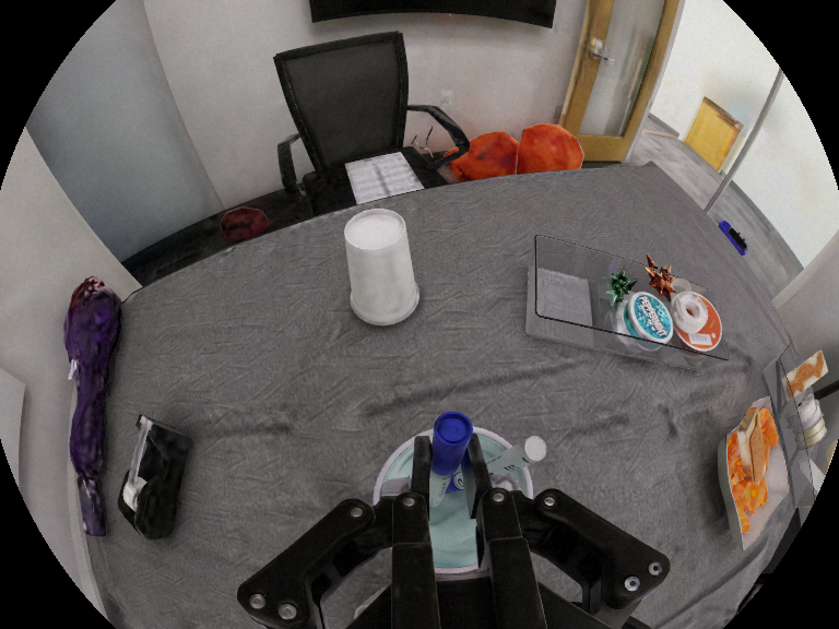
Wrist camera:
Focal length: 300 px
Looking at this wrist-camera photo, should the end effector go up or down to be pointed right at the white paper cup at x=383, y=246? Use a full sentence.
To point straight at the white paper cup at x=383, y=246, the robot's hand shifts in its camera picture up.
Does the black tape dispenser appear on the left or right relative to the tool tip? Use a full sentence.
In this image, the black tape dispenser sits on the gripper's left.
Sideways and up-down adjustment to point the claw at the clear case at x=568, y=310? Use a full sentence.
The alignment correction needed for the clear case at x=568, y=310 in the end effector's frame is 186 mm right and 10 mm up.
How far apart sideways are the gripper tips and the white paper cup at x=383, y=246, and in what direction? Use a full sentence.
To be in line with the white paper cup at x=383, y=246, the fingertips should slide 47 mm left.
in my own camera frame should I move up or down so I'm pointing straight at the black tape dispenser
Use a full sentence.
Seen from the hand camera, aiming at the black tape dispenser calls for a shift down.
